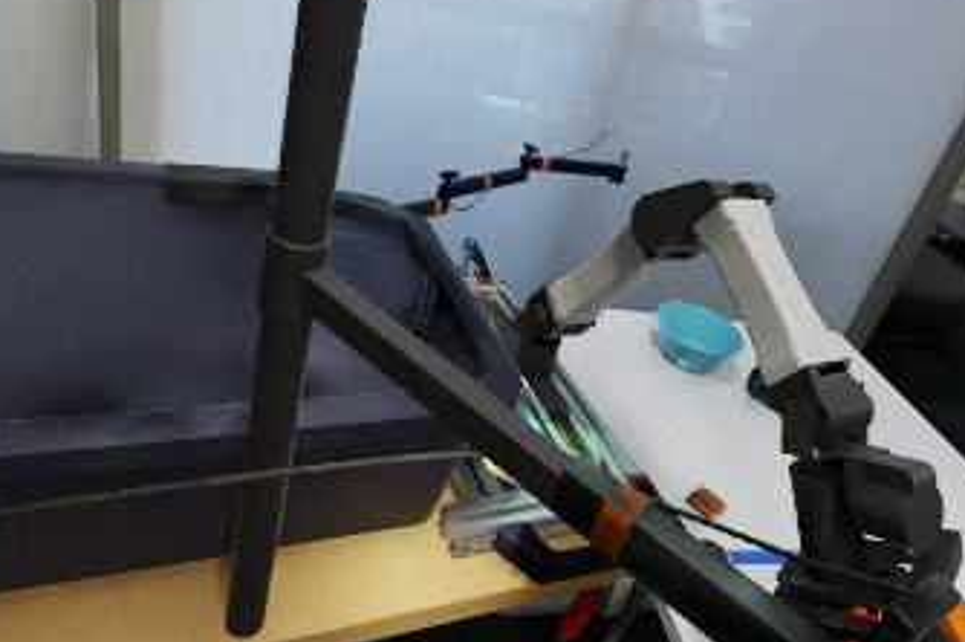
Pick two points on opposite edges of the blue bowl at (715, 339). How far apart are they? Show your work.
Real size ≈ 16.8 cm
Edge pixels: (656, 320), (732, 358)
Size in pixels = √((732 − 656)² + (358 − 320)²) = 85 px
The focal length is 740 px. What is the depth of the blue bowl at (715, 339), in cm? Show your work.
Distance from the camera = focal length × real size ÷ size in pixels = 740 × 16.8 ÷ 85 = 146.3 cm
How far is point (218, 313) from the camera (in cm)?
72.2
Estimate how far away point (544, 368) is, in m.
1.052
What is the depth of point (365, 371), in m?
0.708
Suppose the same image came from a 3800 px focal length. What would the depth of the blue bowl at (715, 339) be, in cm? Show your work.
Distance from the camera = focal length × real size ÷ size in pixels = 3800 × 16.8 ÷ 85 = 751.1 cm
